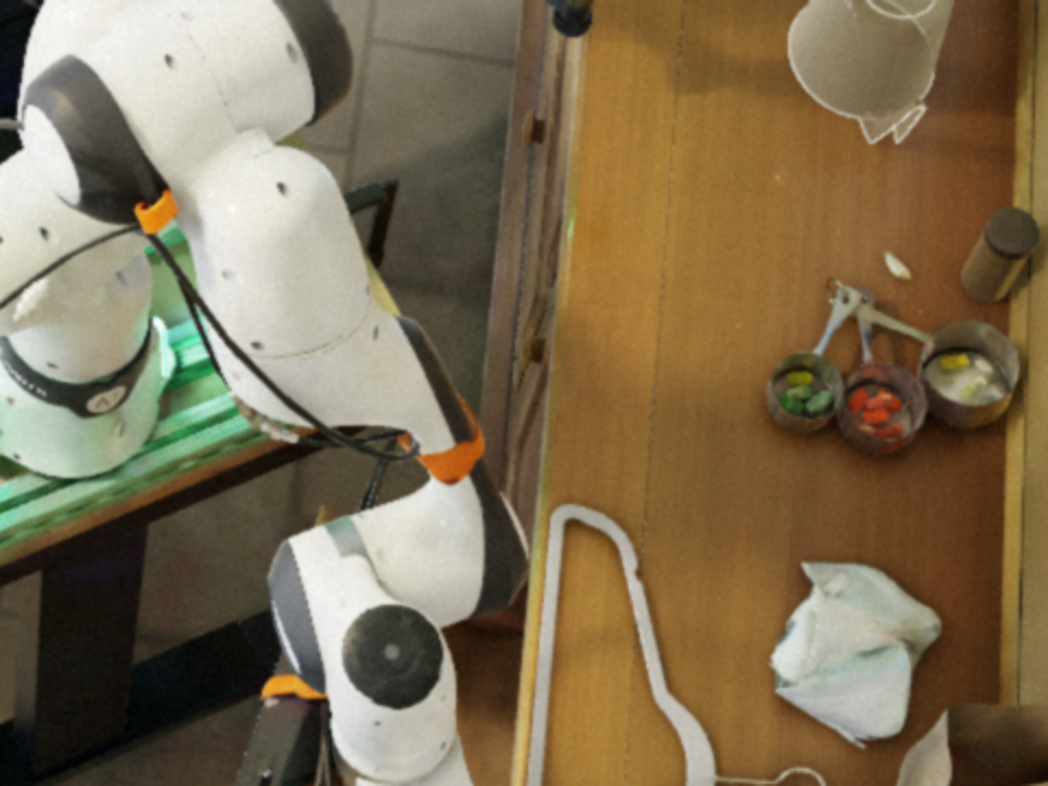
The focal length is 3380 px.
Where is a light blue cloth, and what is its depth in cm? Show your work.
Position in the image: (841, 625)
Opposite edges: (786, 624), (910, 675)
Apparent size = sqrt((910 - 786)^2 + (675 - 624)^2) = 134 px
Real size: about 11.0 cm
Depth = focal length * real size / apparent size = 3380 * 11.0 / 134 = 277.5 cm
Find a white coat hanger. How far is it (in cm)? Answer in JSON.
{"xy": [697, 754], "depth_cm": 267.1}
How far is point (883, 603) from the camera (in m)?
2.738
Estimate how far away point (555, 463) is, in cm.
275.9
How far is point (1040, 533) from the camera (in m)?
2.720
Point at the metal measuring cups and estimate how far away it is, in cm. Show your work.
Position in the image: (990, 337)
Opposite edges: (805, 351), (1003, 410)
Apparent size = sqrt((1003 - 805)^2 + (410 - 351)^2) = 207 px
Real size: about 17.4 cm
Depth = focal length * real size / apparent size = 3380 * 17.4 / 207 = 284.1 cm
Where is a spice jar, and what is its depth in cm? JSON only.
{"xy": [983, 284], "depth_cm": 287.2}
